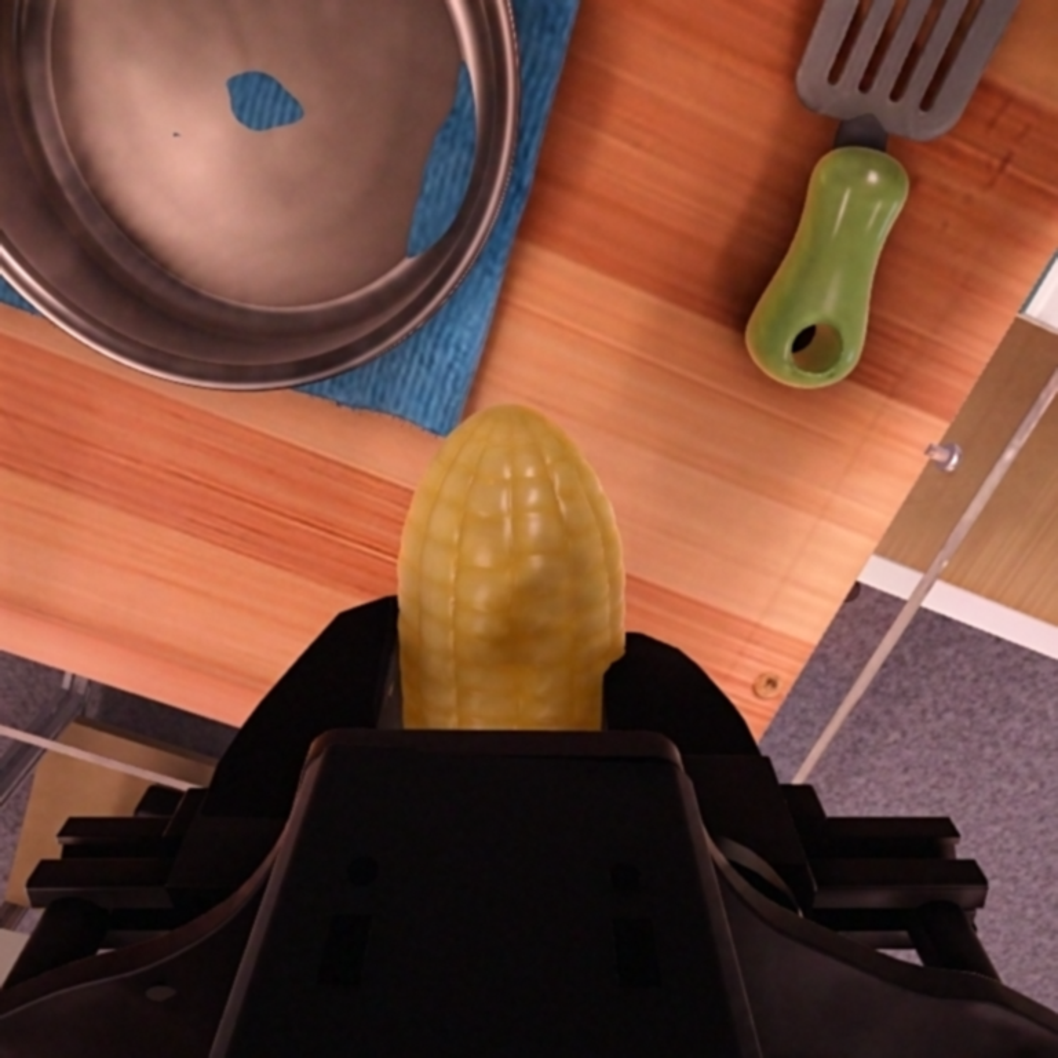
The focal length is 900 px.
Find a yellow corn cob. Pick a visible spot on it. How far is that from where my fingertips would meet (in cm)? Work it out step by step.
Where the fingertips would meet: pixel (510, 674), depth ≈ 13.9 cm
Yellow corn cob: pixel (536, 507), depth ≈ 10.9 cm
Ahead = object depth − fingertip depth = 10.9 − 13.9 = -3.0 cm
Right of the fingertips ≈ 0.4 cm
Down from the fingertips ≈ -2.5 cm
Total distance = √(ahead² + right² + down²) = √((-3.0)² + 0.4² + (-2.5)²) = 3.9 cm
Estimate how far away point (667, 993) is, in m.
0.047
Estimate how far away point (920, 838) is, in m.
0.099
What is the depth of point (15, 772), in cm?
67.1
